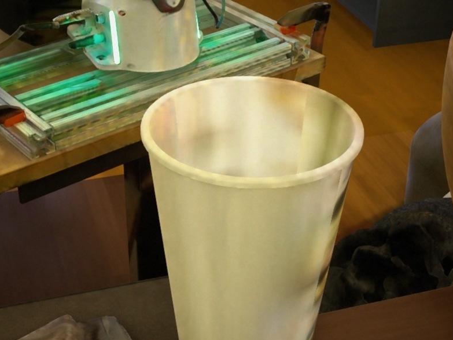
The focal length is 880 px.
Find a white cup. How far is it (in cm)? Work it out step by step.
Pixel: (279, 207)
Edges: (160, 223), (338, 223)
Span in pixels = 338 - 160 = 178 px
True span ~ 7.0 cm
Distance = focal length * true span / span in pixels = 880 * 7.0 / 178 = 34.6 cm
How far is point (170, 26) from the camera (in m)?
1.24
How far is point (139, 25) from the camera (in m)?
1.23
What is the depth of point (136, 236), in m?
1.43
